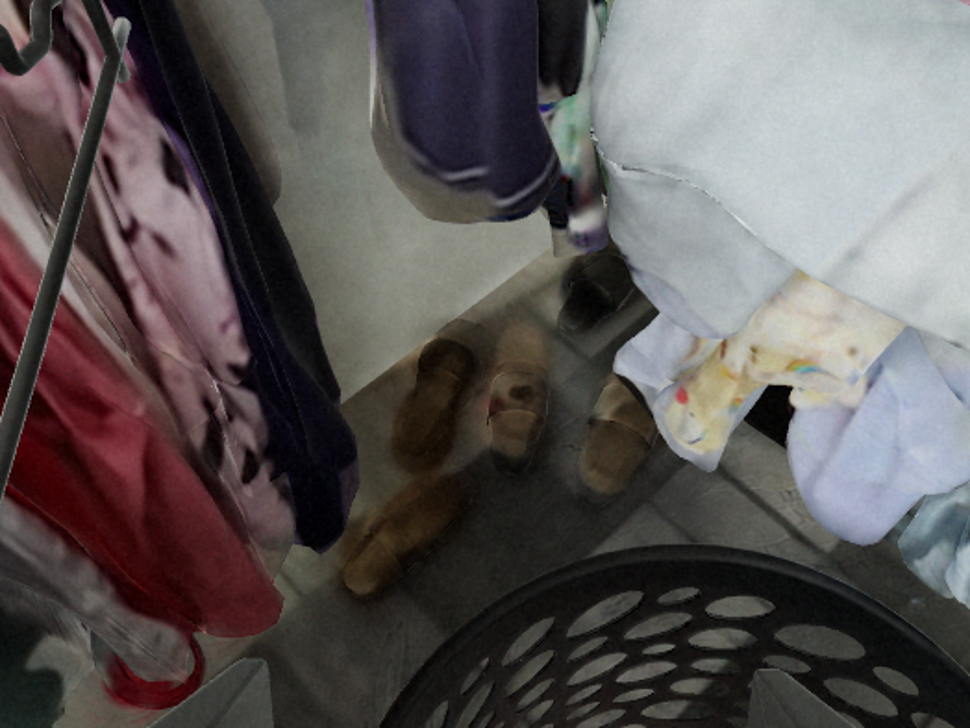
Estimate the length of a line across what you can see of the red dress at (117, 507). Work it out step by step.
Real size ≈ 7.7 cm
Endpoints: (85, 551), (166, 440)
Apparent size = √((166 - 85)² + (551 - 440)²) = 137 px
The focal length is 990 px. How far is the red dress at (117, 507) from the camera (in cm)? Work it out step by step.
Distance from the camera = focal length × real size / apparent size = 990 × 7.7 / 137 = 55.6 cm
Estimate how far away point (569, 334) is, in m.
1.445
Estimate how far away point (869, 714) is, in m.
0.697
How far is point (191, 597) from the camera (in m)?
0.692
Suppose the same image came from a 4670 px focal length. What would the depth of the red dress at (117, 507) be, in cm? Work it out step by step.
Distance from the camera = focal length × real size / apparent size = 4670 × 7.7 / 137 = 262.5 cm
